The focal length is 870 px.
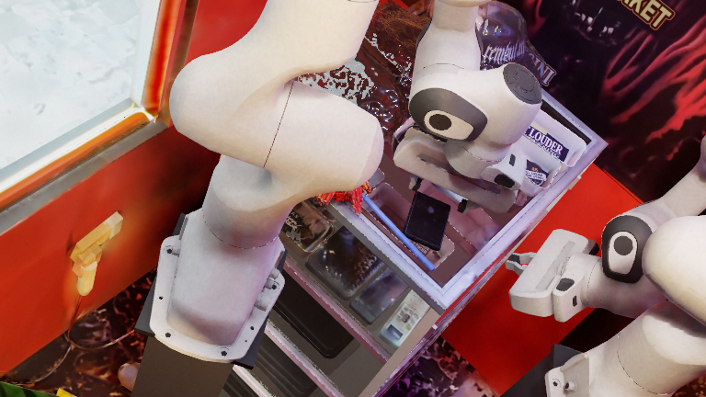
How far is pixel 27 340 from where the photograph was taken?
6.714ft

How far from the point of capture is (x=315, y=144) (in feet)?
3.210

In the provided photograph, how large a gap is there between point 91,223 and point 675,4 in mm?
1274

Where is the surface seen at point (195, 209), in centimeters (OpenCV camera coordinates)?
(-42.2, 2.8, 232.5)

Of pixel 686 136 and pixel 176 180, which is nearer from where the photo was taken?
pixel 686 136

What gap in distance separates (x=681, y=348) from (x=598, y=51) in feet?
2.481

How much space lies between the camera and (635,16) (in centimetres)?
163.6

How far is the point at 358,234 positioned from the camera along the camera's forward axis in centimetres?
140.9

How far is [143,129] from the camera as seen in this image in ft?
6.170

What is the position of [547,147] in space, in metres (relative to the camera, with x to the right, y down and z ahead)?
(0.363, -0.095, 1.622)

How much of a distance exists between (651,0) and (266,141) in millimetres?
948

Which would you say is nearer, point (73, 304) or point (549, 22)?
point (549, 22)

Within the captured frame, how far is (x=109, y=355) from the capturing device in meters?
2.188

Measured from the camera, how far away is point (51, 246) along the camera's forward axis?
1.831 meters

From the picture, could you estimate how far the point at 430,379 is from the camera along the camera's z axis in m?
2.440

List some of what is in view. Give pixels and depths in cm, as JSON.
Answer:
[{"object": "white sticker tray", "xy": [552, 129], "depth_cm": 165.0}]

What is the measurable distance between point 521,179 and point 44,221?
0.971 meters

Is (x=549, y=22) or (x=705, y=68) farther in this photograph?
(x=549, y=22)
